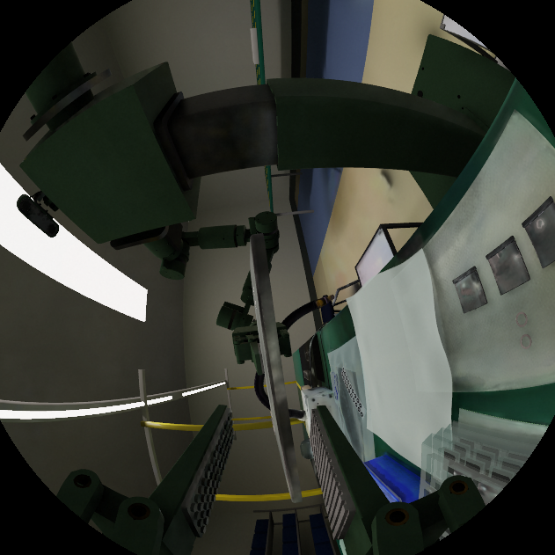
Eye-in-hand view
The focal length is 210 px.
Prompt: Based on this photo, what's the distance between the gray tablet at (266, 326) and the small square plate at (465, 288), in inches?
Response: 5.7

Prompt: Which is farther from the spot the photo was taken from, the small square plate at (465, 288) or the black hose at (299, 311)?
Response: black hose

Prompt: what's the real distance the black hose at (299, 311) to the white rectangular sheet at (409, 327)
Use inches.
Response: 18.3

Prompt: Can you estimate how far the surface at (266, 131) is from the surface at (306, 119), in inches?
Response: 2.6

